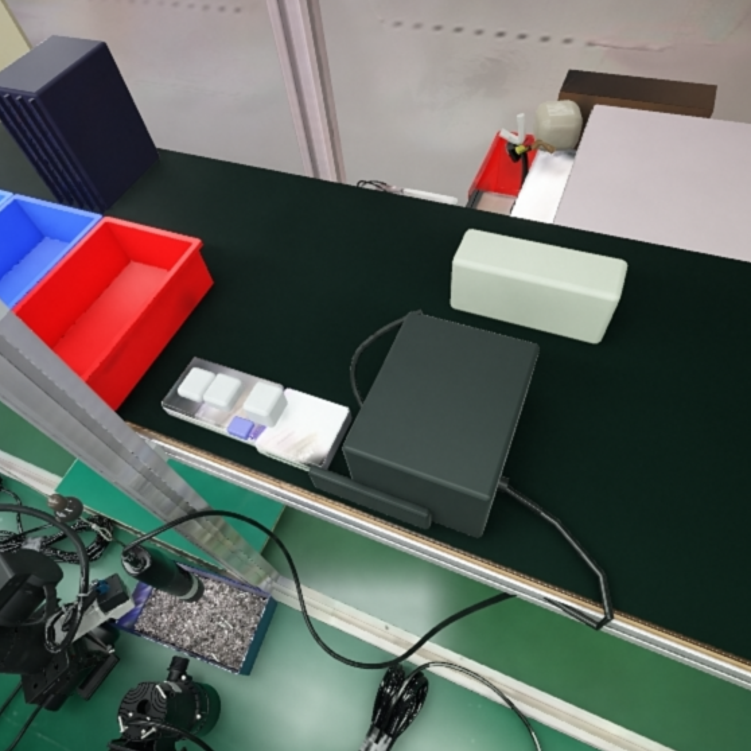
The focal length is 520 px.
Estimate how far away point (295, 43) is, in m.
0.538
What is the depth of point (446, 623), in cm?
52.1
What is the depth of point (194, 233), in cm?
63.2
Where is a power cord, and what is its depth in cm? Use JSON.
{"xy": [486, 602], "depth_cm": 46.5}
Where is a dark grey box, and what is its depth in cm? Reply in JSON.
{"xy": [427, 428], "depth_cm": 36.3}
